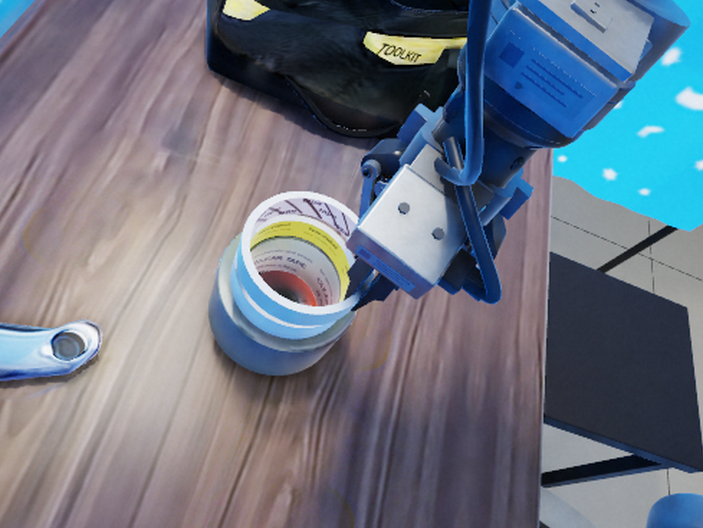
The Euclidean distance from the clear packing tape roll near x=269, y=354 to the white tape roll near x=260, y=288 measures 8 centimetres.
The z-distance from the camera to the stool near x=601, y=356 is 97 centimetres.
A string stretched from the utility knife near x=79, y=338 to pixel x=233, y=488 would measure 16 centimetres.
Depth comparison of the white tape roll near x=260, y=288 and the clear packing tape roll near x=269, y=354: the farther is the clear packing tape roll.
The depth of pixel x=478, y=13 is 15 centimetres.
